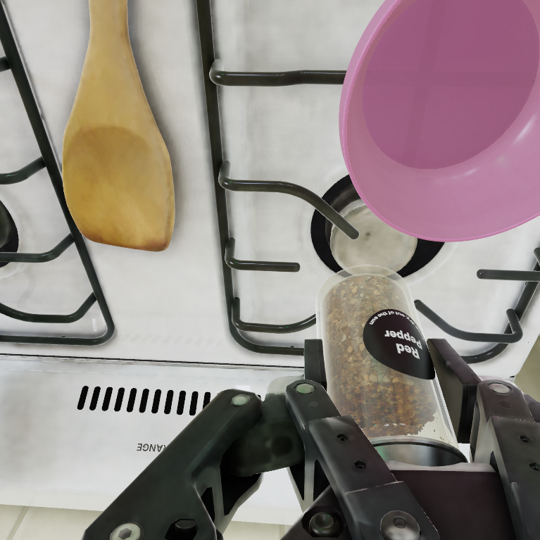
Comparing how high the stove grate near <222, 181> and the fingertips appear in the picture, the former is higher.
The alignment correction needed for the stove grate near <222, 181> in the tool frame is 7 cm left and 7 cm up.
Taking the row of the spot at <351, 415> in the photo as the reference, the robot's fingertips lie above it.
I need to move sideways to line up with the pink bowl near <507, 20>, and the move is 6 cm right.
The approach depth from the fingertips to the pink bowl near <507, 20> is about 6 cm.
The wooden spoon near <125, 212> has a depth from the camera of 27 cm.
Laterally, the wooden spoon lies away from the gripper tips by 14 cm left.
